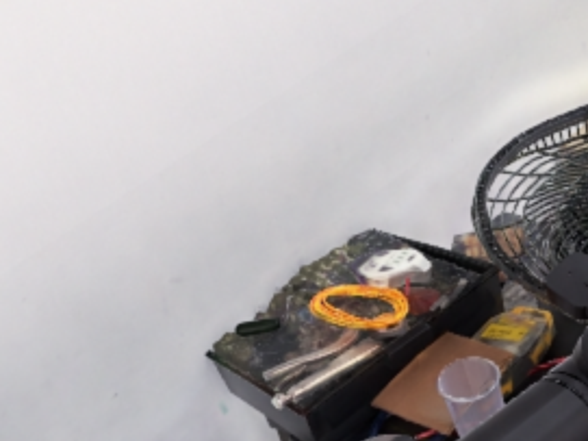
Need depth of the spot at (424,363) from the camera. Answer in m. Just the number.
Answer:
1.19
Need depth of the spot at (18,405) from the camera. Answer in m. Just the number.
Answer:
1.16
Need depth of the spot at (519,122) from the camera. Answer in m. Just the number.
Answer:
1.54
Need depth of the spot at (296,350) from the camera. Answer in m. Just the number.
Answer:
1.23
